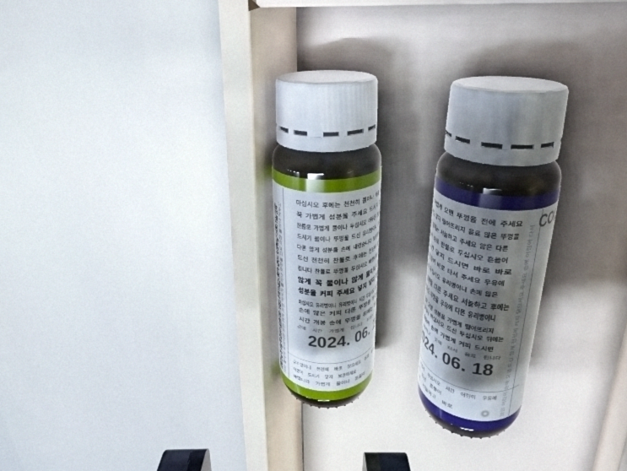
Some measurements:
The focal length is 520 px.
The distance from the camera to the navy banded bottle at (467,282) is 4.2 inches.
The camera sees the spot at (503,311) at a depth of 4.2 inches.
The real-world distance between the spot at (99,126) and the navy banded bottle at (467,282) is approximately 4.1 inches.
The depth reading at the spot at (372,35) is 4.5 inches.
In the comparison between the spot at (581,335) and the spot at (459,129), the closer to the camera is the spot at (459,129).
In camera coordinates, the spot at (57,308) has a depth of 6.9 inches.
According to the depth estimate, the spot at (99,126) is 5.6 inches from the camera.
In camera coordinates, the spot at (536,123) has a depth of 3.6 inches.
